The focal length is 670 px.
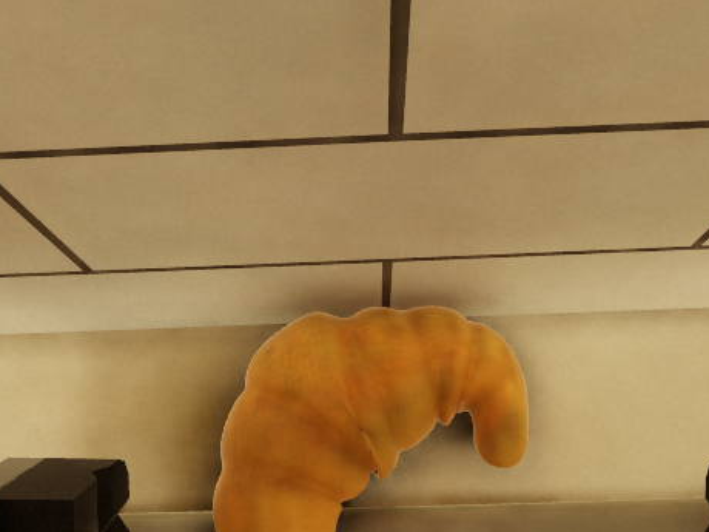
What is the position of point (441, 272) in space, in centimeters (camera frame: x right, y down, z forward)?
(1.5, 0.1, 11.7)

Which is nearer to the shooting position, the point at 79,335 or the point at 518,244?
the point at 518,244

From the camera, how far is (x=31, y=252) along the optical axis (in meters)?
0.104

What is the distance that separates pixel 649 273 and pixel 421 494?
0.060m

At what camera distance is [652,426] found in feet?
0.439

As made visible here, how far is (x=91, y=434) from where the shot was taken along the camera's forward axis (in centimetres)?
13.7

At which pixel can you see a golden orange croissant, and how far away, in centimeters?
(355, 381), 11.6 centimeters

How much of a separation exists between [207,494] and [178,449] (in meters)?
0.011

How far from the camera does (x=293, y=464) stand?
11.1 cm

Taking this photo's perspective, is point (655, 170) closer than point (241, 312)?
Yes

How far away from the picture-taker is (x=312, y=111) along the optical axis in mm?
71

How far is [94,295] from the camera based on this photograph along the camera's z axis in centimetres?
12.4

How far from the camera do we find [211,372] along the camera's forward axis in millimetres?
141

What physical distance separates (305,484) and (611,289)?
0.068 metres

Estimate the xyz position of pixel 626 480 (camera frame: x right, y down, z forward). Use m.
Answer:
(0.053, 0.042, 0.130)

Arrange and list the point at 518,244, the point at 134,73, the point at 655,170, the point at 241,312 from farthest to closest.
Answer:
the point at 241,312
the point at 518,244
the point at 655,170
the point at 134,73

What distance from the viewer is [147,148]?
0.076m

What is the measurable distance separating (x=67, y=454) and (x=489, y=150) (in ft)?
0.350
